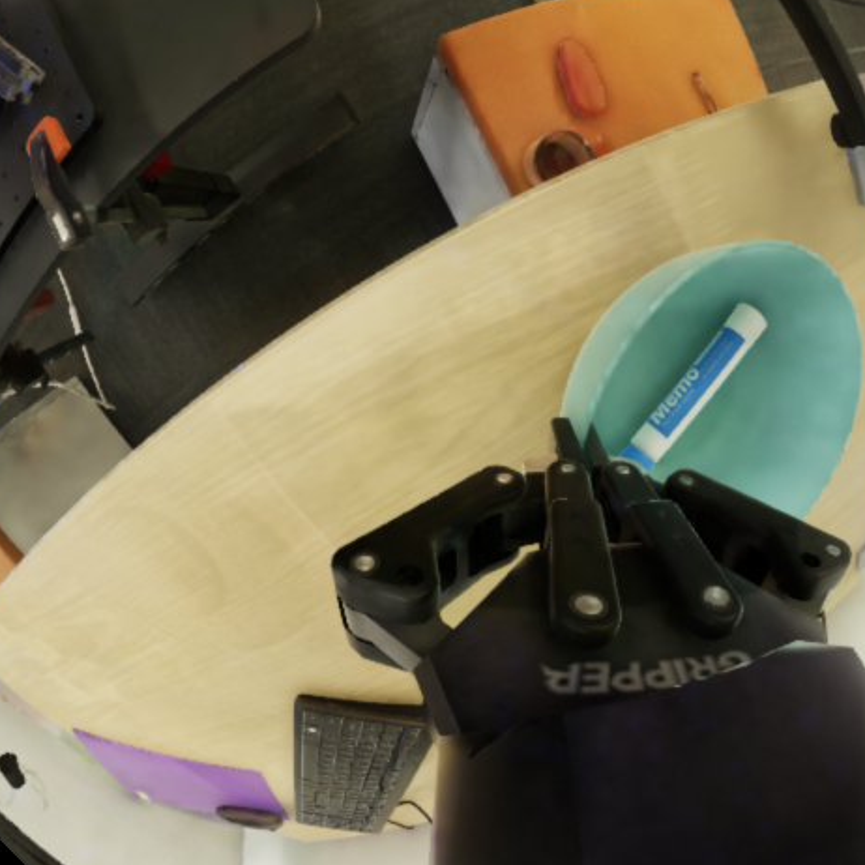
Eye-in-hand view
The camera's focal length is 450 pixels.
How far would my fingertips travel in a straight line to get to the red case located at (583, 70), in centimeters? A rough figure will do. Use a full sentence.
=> The separation between the fingertips and the red case located at (583, 70) measures 41 cm.
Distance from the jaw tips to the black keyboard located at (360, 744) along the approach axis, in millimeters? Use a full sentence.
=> The forward distance from the fingertips along the gripper's pointing direction to the black keyboard located at (360, 744) is 43 mm.
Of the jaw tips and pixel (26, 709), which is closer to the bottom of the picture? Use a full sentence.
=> Pixel (26, 709) is nearer the bottom of the picture than the jaw tips.
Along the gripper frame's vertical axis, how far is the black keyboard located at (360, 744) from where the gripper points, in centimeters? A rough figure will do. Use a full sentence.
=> In the gripper's own frame, the vertical correction needed to align with the black keyboard located at (360, 744) is 37 cm down.
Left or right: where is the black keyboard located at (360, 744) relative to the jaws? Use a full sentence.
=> Relative to the end effector, the black keyboard located at (360, 744) falls on the left.
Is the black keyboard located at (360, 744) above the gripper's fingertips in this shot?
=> No.
